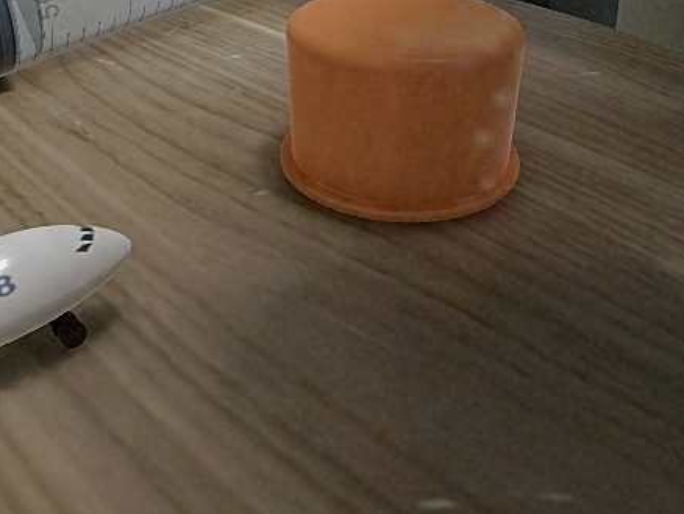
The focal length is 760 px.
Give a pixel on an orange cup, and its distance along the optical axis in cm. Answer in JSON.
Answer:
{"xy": [422, 89], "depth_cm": 15.1}

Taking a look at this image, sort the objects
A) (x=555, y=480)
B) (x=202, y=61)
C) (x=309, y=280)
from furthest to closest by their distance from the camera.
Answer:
(x=202, y=61)
(x=309, y=280)
(x=555, y=480)

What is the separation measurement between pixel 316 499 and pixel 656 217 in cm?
11.0

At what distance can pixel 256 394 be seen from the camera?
125 millimetres

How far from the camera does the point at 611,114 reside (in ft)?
0.714

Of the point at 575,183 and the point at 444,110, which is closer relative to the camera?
the point at 444,110

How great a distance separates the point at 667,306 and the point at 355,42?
0.278 ft

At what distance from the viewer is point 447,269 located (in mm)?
155

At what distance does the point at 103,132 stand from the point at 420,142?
0.317 feet

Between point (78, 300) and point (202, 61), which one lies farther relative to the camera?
point (202, 61)

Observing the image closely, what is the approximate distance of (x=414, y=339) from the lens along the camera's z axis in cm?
13.7

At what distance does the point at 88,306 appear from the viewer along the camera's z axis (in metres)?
0.142

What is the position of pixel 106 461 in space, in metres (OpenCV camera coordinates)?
(-0.036, 0.033, 0.112)

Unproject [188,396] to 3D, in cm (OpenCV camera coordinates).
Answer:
(-2.6, 2.4, 12.4)

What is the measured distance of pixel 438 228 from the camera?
16.7cm

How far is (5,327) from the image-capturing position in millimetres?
112

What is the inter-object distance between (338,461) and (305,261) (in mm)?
53

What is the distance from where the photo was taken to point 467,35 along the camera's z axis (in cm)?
16.0
